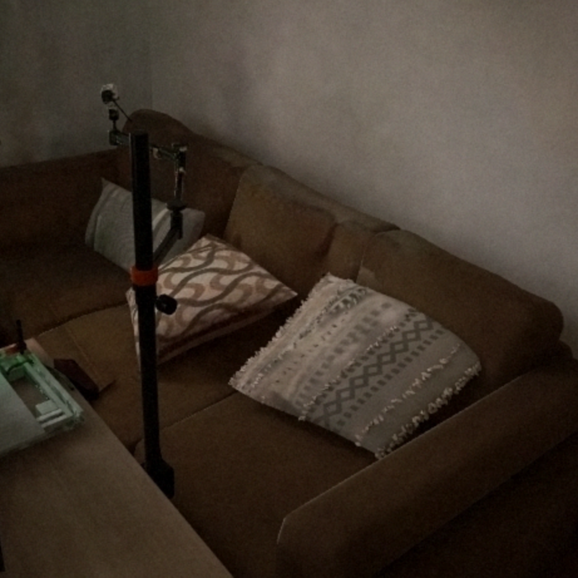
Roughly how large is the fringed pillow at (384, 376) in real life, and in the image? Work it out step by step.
Actual size ≈ 52.3 cm
Edges: (279, 327), (442, 404)
Size in the image = √((442 - 279)² + (404 - 327)²) = 180 px
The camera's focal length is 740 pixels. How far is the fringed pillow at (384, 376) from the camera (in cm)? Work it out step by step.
Depth = focal length × actual size / size in the image = 740 × 52.3 / 180 = 215.0 cm
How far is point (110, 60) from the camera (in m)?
3.391
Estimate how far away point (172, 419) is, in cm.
211.9
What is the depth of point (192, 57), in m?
3.277
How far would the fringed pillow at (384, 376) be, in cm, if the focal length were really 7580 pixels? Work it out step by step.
Depth = focal length × actual size / size in the image = 7580 × 52.3 / 180 = 2202.4 cm
